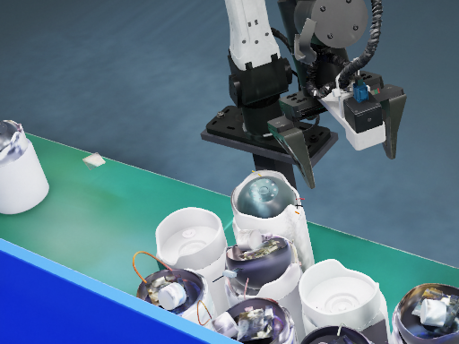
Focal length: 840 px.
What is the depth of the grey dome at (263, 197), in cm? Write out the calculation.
Physical size: about 7.1 cm
Opposite edges: (237, 197), (295, 197)
Size in the image = 295 - 237 = 58 px
Depth = focal length * physical size / size in the image = 840 * 7.1 / 58 = 102.8 cm
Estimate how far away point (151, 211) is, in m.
1.250
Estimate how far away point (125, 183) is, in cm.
132.0
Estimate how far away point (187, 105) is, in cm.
290.2
